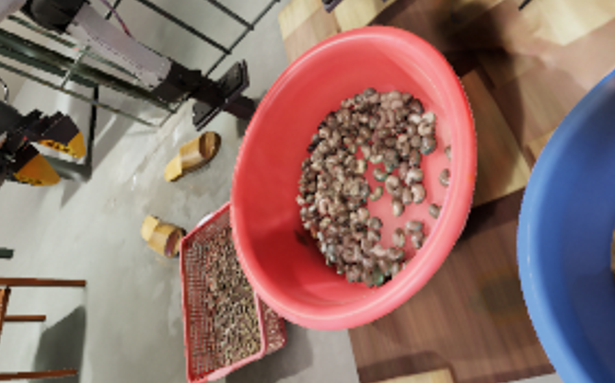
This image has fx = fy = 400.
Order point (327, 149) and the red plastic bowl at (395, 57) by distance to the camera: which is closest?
The red plastic bowl at (395, 57) is in front.
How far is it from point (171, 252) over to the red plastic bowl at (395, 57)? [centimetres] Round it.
That's roughly 84 centimeters.
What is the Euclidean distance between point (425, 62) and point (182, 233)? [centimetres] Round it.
Roughly 84 centimeters.
